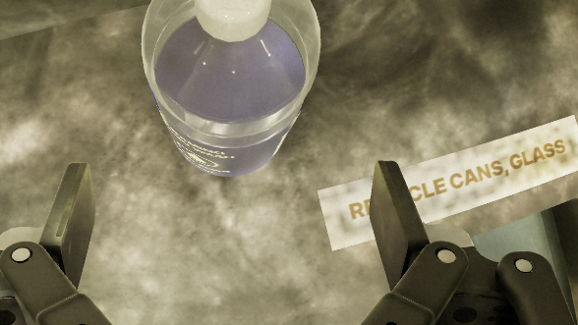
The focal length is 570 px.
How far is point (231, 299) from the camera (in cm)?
30.1
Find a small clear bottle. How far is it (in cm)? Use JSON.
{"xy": [244, 110], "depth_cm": 18.3}
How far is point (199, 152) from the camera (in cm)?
24.8
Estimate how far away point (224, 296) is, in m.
0.301
